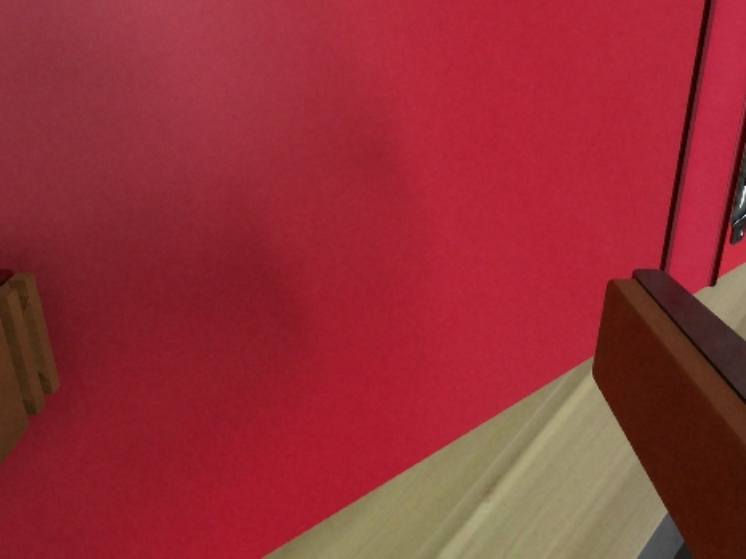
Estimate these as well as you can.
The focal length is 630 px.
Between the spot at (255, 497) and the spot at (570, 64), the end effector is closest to the spot at (255, 497).
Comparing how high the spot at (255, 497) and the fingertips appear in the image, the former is lower.
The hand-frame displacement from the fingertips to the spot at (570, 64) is 5.5 cm to the right, 2.0 cm up and 9.2 cm forward.
